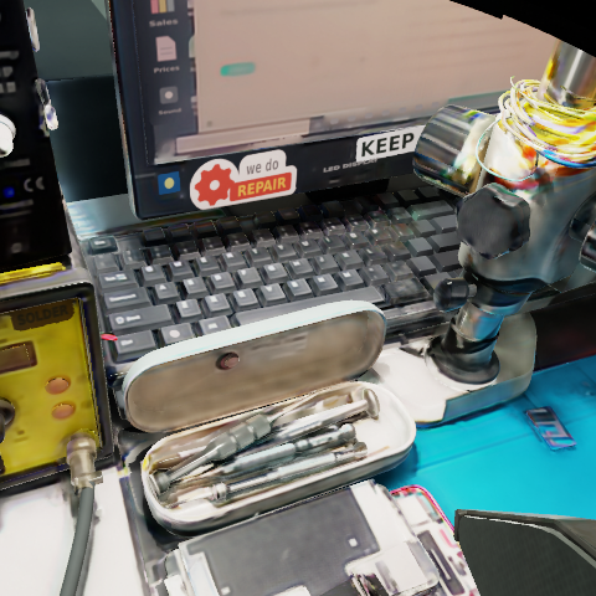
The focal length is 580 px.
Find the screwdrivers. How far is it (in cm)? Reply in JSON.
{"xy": [359, 446], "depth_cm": 33.3}
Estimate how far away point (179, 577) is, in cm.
27.8
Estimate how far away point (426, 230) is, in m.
0.439
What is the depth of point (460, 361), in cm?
36.6
